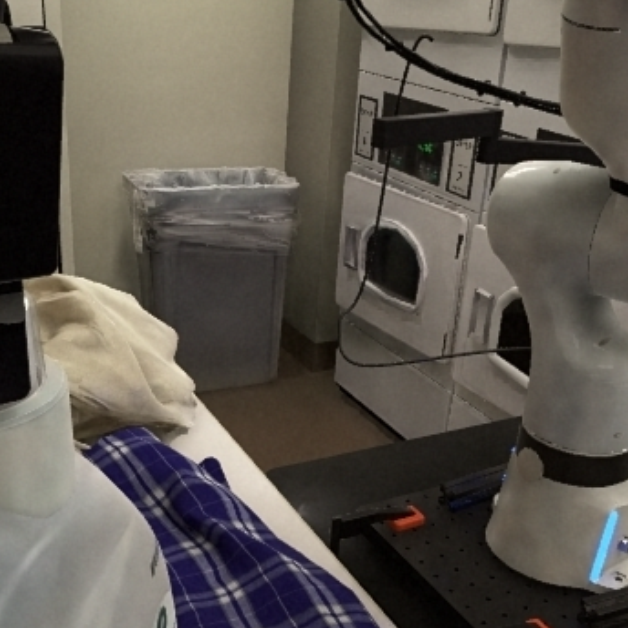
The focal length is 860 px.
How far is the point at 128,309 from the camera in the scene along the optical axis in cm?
107.2

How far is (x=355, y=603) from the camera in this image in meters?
0.706

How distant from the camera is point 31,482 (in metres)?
0.259

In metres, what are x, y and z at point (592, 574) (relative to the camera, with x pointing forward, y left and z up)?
(0.812, -0.270, -0.253)

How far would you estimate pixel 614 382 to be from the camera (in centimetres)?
76.5

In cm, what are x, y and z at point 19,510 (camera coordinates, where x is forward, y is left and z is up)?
(25.9, 8.8, -5.9)

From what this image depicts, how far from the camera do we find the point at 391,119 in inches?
46.35

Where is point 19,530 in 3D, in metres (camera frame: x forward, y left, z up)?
(0.258, 0.088, -0.065)

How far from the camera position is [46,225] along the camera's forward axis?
202 millimetres

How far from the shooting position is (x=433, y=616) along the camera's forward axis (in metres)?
0.816

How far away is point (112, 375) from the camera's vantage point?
36.56 inches

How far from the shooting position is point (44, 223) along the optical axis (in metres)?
0.202
